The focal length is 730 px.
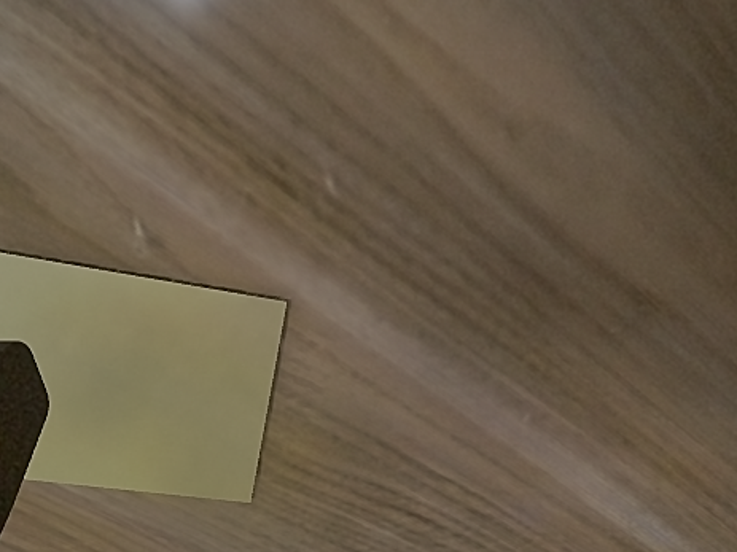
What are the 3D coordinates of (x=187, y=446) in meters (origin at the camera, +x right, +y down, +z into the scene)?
(-0.056, 0.055, 0.237)

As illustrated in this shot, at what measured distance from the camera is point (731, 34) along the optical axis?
0.180 m

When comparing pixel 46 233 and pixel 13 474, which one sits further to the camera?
pixel 46 233

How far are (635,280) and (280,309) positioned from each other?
4.15 inches

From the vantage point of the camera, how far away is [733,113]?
189mm

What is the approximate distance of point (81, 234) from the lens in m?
0.204

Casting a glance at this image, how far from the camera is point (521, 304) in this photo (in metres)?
0.216

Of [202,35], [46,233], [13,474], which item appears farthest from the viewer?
[46,233]

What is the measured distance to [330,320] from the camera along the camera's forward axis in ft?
0.715

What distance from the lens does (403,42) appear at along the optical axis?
0.181m

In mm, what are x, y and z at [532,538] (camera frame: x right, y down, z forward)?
(62, 99, 265)

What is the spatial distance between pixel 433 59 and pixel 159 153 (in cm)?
7.3

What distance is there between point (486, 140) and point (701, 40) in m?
0.059

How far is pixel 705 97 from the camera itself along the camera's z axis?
0.187 meters

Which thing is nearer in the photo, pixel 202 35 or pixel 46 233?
pixel 202 35

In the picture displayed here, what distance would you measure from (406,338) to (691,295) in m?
0.089

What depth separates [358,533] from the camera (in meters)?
0.260

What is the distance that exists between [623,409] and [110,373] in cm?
16.2

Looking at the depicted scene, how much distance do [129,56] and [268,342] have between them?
0.274 ft

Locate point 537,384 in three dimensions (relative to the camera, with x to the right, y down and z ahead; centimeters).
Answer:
(5.5, 3.5, 23.0)

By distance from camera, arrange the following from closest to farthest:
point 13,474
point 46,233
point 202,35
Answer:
point 13,474
point 202,35
point 46,233

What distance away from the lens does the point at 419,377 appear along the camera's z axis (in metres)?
0.228

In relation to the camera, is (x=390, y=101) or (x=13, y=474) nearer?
(x=13, y=474)
